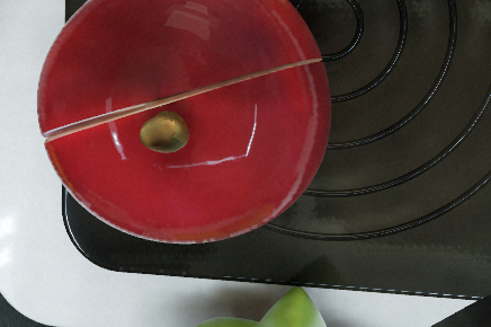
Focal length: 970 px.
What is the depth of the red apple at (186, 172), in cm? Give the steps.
Real size ≈ 4.6 cm
Edges: (80, 203), (329, 131)
Apparent size = √((329 - 80)² + (203 - 131)²) = 259 px
Distance = focal length · real size / apparent size = 970 · 4.6 / 259 = 17.2 cm
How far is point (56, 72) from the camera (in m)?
0.172
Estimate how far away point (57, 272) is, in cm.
22.4
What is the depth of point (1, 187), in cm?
23.0
